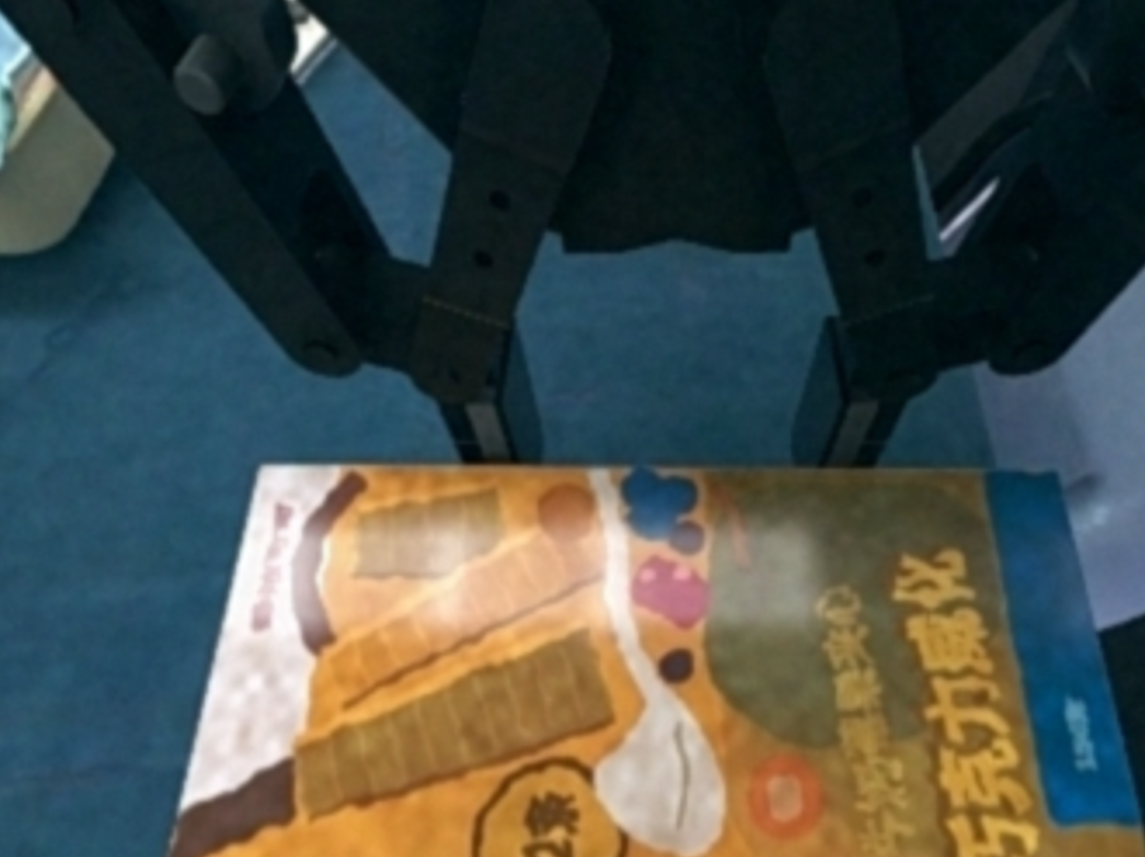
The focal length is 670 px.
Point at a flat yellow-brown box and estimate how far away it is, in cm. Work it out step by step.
Pixel: (886, 789)
Edge pixels: (197, 734), (1123, 740)
Size in pixels = √((1123 - 197)² + (740 - 734)²) = 926 px
True size ≈ 15.1 cm
Distance from the camera = focal length × true size / size in pixels = 670 × 15.1 / 926 = 10.9 cm
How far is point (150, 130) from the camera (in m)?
0.076
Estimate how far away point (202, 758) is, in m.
0.107
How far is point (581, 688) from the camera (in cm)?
11.1
